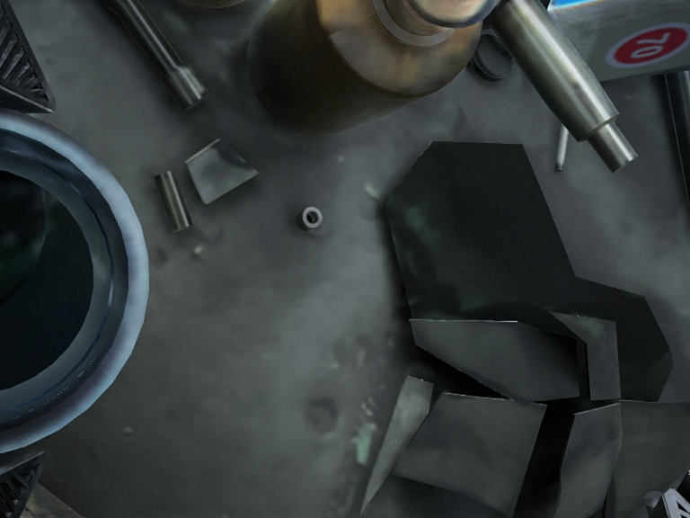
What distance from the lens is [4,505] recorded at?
16.3cm

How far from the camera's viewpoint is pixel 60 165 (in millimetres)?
171

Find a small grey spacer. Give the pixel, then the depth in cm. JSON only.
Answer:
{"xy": [316, 219], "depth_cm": 32.3}

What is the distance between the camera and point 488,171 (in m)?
0.35

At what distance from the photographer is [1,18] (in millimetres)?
158

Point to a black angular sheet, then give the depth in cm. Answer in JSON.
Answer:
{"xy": [576, 382], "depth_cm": 33.2}

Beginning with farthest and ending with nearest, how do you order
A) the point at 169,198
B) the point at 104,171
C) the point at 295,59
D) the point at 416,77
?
the point at 169,198
the point at 295,59
the point at 416,77
the point at 104,171

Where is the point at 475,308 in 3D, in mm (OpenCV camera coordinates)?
(55, 21, 343)

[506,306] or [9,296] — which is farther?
[506,306]

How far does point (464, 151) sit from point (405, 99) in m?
0.10

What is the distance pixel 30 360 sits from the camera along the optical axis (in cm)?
22.5

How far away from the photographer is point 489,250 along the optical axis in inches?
13.51

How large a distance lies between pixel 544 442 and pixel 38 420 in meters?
0.25

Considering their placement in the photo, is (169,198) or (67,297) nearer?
(67,297)

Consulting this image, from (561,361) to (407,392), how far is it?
0.07 m

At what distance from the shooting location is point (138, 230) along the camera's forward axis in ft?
0.56

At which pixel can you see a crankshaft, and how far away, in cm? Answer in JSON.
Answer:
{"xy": [535, 53], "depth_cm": 30.0}

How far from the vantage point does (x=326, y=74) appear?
25.6cm

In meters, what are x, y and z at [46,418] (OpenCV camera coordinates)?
(-0.060, 0.032, 0.164)

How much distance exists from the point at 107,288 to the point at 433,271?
0.18 metres
